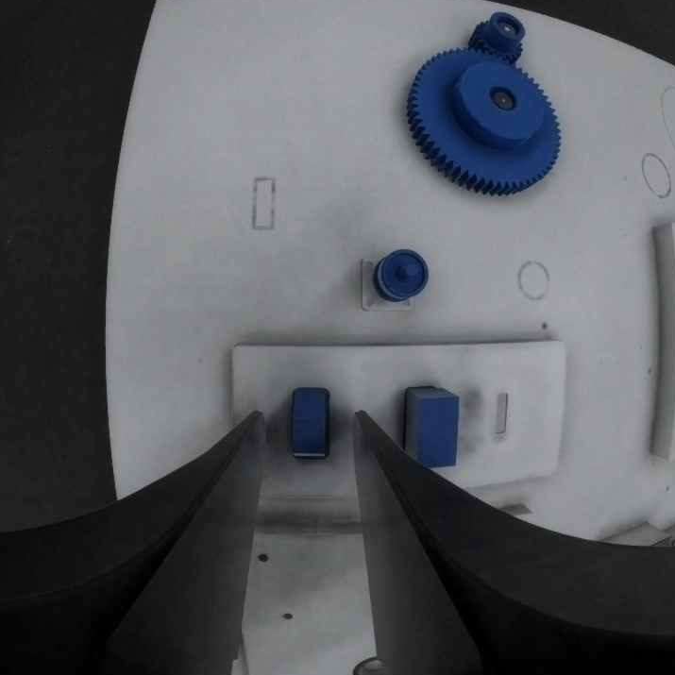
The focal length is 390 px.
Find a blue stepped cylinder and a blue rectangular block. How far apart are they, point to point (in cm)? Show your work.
Blue stepped cylinder: pixel (389, 275), depth: about 10.5 cm
Blue rectangular block: pixel (428, 434), depth: about 10.3 cm
Offset in the image plane: about 4.6 cm
Depth offset = 10.5 - 10.3 = 0.2 cm
Distance = sqrt(offset in the image plane^2 + depth offset^2) = sqrt(4.6^2 + 0.2^2) = 4.6 cm
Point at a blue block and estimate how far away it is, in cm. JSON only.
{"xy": [309, 432], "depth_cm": 10.2}
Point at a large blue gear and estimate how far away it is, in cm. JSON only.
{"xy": [527, 131], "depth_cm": 11.4}
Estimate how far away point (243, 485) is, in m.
0.080
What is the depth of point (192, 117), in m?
0.135
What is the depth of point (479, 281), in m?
0.131
